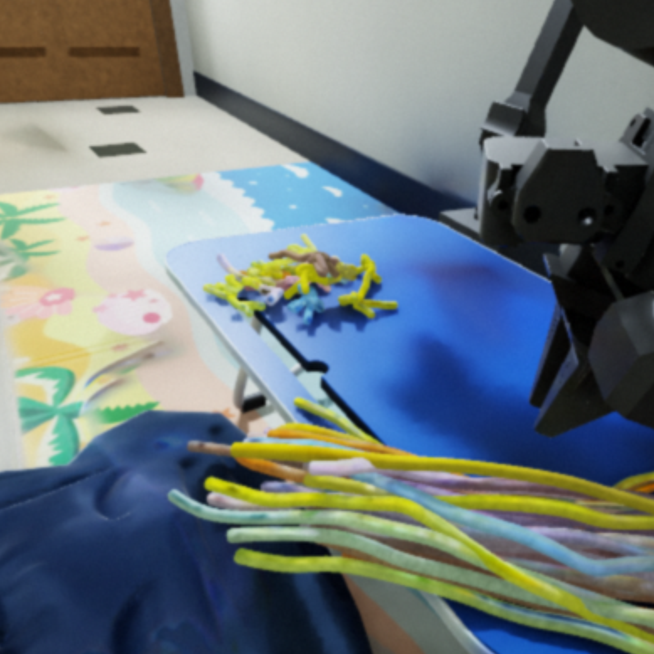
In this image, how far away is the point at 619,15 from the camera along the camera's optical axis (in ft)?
0.42

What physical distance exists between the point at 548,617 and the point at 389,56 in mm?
1380

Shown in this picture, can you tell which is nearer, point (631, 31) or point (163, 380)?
point (631, 31)

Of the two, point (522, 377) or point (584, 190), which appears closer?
point (584, 190)

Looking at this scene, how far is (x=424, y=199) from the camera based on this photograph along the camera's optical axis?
4.472 feet

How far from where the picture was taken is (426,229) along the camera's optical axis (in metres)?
0.77

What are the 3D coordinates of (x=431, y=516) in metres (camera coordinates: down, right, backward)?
(0.105, 0.058, -0.284)

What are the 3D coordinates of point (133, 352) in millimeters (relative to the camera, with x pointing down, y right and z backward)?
(45, -308, -915)

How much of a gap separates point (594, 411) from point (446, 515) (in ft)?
0.33

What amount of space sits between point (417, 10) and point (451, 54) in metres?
0.15

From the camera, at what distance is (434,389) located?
0.44m

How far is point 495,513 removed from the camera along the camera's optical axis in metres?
0.29

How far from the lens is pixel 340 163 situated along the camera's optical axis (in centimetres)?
170.3

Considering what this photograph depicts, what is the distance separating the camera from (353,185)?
1.66 meters

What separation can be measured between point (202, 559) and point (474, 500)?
29.3cm

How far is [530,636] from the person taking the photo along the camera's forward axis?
0.843 feet

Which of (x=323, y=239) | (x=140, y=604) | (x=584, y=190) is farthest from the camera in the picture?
(x=323, y=239)
